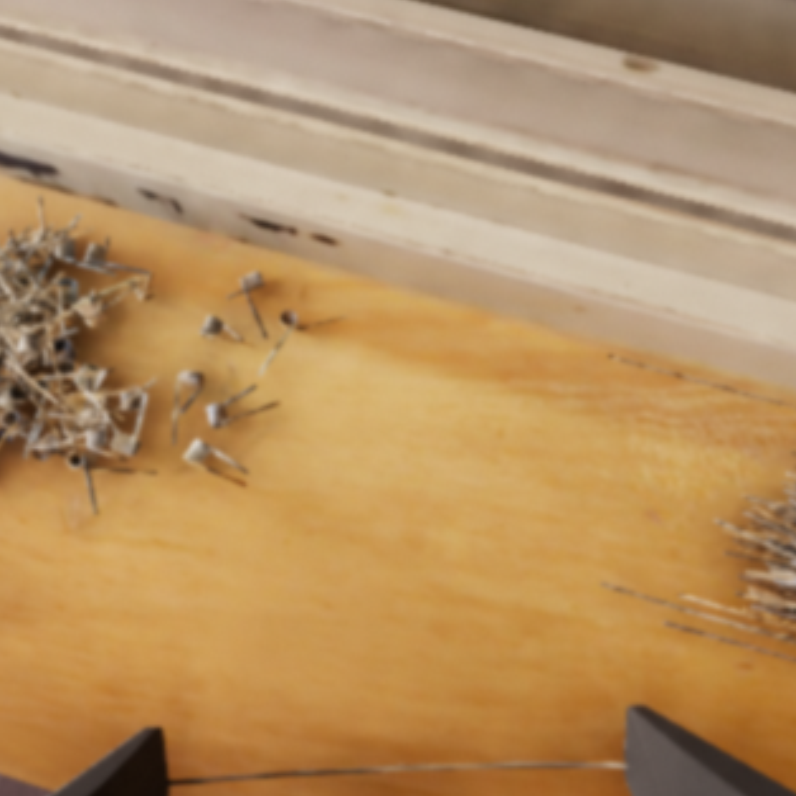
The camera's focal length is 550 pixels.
Is the cream rail at 209,34 higher or lower than the gripper's aim point in the wrist camera, and by what distance? Tell me briefly.
Target offset 12.7 cm up.
Horizontal alignment with the cream rail at 209,34 requires moving which way, left or right? Tell me briefly.
Left!
What is the remaining forward travel for the fingers to reach the cream rail at 209,34? Tell me briefly.
Around 3.4 cm to go.
